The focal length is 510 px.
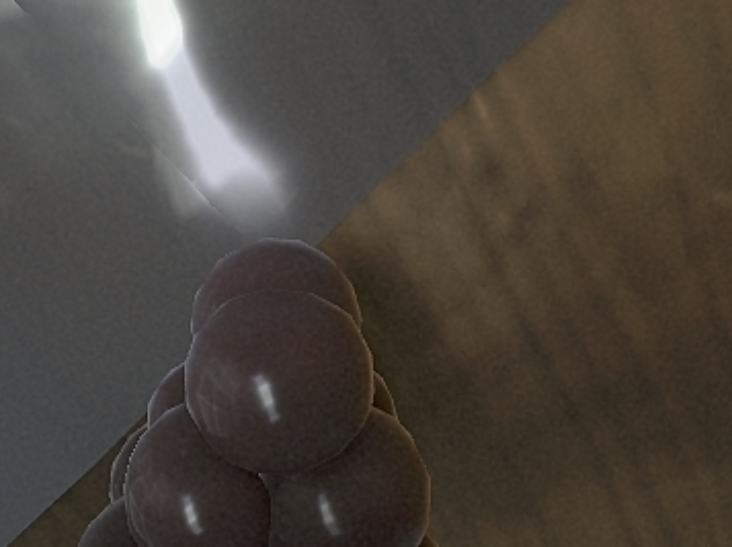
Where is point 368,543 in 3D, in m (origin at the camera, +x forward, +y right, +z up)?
(0.043, 0.000, -0.023)

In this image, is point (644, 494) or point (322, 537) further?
point (644, 494)

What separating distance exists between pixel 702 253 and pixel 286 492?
0.09 meters

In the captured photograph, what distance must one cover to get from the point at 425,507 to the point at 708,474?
3.77 inches

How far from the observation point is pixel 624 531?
0.400ft

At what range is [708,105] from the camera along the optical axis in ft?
0.30

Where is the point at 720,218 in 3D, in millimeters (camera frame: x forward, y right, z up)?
(98, 55, 8)

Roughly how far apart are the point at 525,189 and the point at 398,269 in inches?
0.92

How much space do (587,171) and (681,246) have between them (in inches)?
0.88

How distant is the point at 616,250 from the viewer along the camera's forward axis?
0.10 metres

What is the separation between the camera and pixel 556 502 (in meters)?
0.12

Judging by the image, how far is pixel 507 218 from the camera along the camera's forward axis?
0.300 ft

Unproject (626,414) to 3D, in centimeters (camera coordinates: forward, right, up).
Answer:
(11.0, 4.7, -2.8)

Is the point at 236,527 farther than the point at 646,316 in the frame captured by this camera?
No

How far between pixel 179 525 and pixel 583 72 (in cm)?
8.2

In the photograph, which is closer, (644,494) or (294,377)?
(294,377)

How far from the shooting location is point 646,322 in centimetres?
10.3

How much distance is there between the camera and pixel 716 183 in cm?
9.6

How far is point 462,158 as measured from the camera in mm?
87

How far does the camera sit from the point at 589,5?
8.2cm
